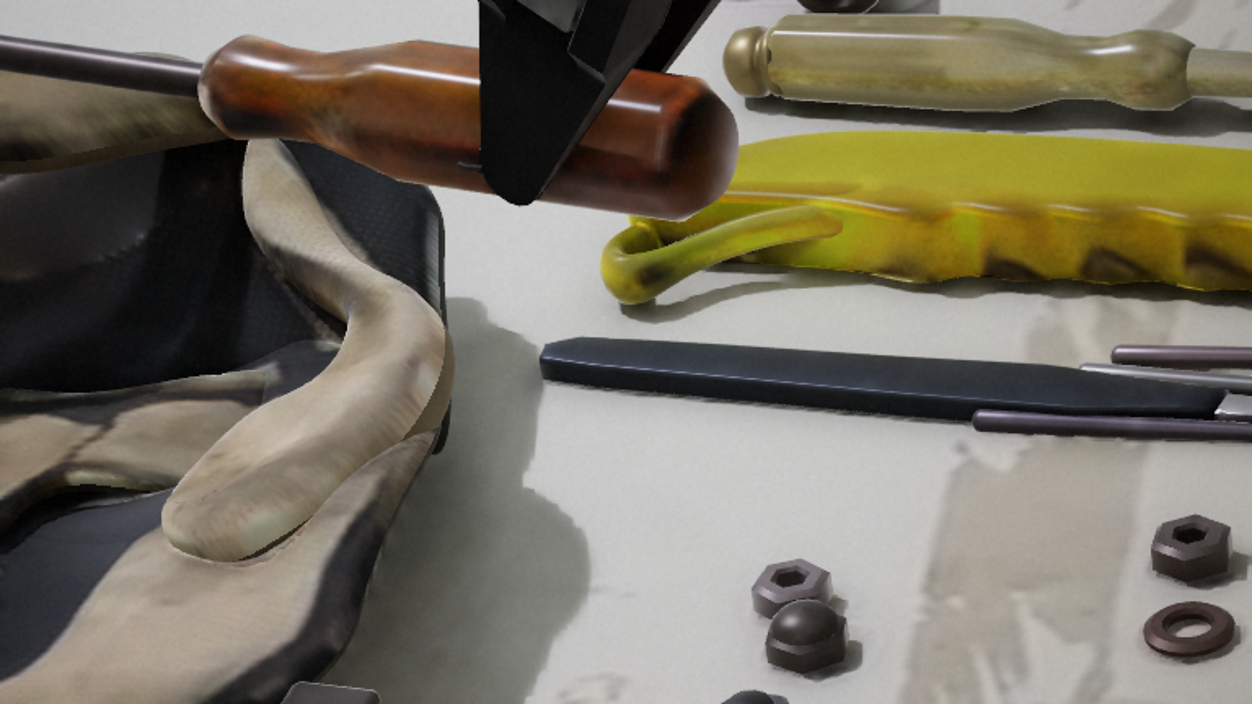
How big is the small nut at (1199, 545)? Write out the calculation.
Actual span ≈ 1.2 cm
Edges: (1150, 558), (1232, 537)
Span in the image = √((1232 − 1150)² + (558 − 537)²) = 85 px
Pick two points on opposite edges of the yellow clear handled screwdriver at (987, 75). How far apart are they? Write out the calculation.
Actual span ≈ 1.6 cm
Edges: (987, 16), (987, 110)
Span in the image = 110 − 16 = 94 px
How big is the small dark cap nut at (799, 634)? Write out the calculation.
Actual span ≈ 1.1 cm
Edges: (769, 627), (847, 646)
Span in the image = √((847 − 769)² + (646 − 627)²) = 80 px
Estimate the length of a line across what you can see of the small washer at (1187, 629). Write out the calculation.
Actual span ≈ 1.3 cm
Edges: (1143, 629), (1235, 629)
Span in the image = 1235 − 1143 = 92 px
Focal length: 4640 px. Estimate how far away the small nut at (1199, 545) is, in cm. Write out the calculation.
Distance = focal length × actual span ÷ span in the image = 4640 × 1.2 ÷ 85 = 65.5 cm
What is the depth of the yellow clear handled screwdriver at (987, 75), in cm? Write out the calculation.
Distance = focal length × actual span ÷ span in the image = 4640 × 1.6 ÷ 94 = 79.0 cm
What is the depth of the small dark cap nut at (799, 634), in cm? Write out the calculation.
Distance = focal length × actual span ÷ span in the image = 4640 × 1.1 ÷ 80 = 63.8 cm
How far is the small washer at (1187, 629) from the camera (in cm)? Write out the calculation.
Distance = focal length × actual span ÷ span in the image = 4640 × 1.3 ÷ 92 = 65.6 cm
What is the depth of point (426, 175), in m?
0.558
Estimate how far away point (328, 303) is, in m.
0.708
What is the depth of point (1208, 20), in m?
0.822
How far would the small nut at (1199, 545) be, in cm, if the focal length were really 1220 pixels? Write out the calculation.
Distance = focal length × actual span ÷ span in the image = 1220 × 1.2 ÷ 85 = 17.2 cm
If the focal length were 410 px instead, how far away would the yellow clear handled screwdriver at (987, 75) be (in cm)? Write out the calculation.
Distance = focal length × actual span ÷ span in the image = 410 × 1.6 ÷ 94 = 7.0 cm
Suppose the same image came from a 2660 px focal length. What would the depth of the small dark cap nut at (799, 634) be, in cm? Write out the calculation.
Distance = focal length × actual span ÷ span in the image = 2660 × 1.1 ÷ 80 = 36.6 cm
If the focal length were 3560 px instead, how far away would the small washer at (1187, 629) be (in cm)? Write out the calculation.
Distance = focal length × actual span ÷ span in the image = 3560 × 1.3 ÷ 92 = 50.3 cm
